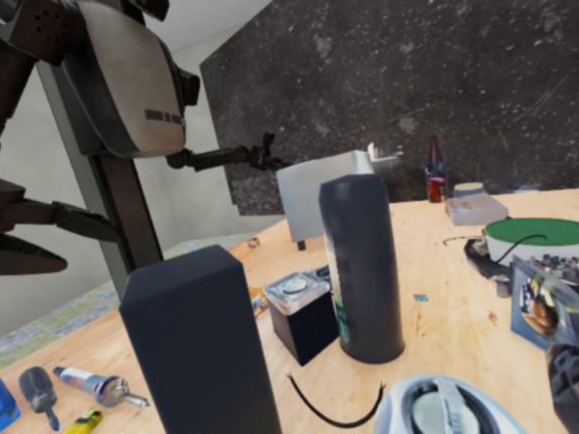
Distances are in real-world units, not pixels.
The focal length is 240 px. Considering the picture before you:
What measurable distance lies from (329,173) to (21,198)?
516mm

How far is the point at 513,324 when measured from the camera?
273mm

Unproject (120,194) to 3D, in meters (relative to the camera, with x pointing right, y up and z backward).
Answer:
(-0.546, 0.072, -0.750)

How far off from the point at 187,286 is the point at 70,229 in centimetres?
28.6

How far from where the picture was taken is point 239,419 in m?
0.16

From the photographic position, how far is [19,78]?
47.2cm

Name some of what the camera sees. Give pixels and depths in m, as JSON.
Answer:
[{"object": "black cylinder", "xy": [350, 246], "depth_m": 0.239}, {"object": "screwdriver", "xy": [34, 394], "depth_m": 0.277}, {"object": "tall black speaker", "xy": [221, 352], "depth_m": 0.149}, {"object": "brown bottle", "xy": [434, 170], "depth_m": 0.847}, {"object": "small cube speaker", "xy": [302, 297], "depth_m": 0.295}]

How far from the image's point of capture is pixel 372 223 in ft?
0.76

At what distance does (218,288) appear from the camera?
5.61 inches

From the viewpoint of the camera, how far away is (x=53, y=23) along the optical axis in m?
0.44

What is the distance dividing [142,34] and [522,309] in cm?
92.1

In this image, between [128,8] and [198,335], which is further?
[128,8]

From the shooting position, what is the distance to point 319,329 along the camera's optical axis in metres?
0.30

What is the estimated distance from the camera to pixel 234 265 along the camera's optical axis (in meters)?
0.15

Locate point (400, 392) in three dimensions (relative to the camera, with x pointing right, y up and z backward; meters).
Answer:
(0.071, -0.114, -0.157)

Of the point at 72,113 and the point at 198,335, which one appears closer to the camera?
the point at 198,335

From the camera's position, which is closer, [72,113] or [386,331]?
[386,331]

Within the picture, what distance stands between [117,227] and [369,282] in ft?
2.58
